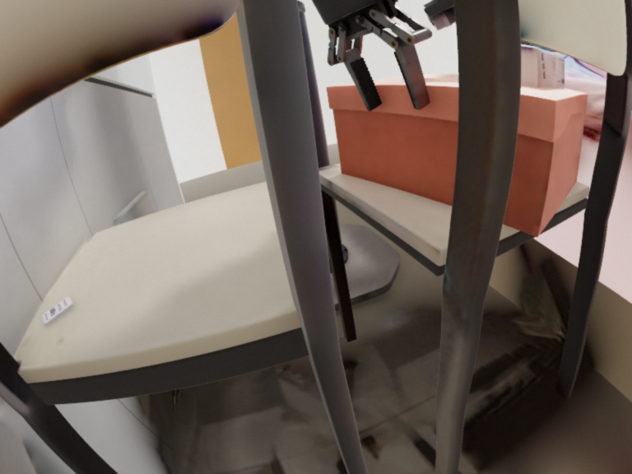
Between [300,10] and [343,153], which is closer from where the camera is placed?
[343,153]

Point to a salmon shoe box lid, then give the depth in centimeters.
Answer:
(536, 106), 17.2 centimeters

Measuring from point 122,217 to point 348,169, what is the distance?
497mm

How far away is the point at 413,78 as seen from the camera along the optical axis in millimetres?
239

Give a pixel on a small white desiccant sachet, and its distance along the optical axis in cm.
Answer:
(57, 309), 22.4 cm

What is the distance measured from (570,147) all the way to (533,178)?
0.110 meters

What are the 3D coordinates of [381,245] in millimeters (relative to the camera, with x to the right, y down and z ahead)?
(222, 29, 962)

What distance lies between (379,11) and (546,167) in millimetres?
202

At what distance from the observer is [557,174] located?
0.208 metres

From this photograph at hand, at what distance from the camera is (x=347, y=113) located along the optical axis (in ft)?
1.282

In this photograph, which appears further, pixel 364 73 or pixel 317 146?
pixel 317 146

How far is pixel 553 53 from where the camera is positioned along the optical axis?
24.3 centimetres

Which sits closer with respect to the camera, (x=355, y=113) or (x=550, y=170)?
(x=550, y=170)

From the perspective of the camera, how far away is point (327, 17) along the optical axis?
241 mm

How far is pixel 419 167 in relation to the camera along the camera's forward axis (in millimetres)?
321

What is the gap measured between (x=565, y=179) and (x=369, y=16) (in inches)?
11.15

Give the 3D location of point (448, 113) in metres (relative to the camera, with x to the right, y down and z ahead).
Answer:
(0.134, -0.124, 0.253)

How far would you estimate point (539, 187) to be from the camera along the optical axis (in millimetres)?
201

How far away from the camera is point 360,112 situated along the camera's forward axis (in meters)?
0.367
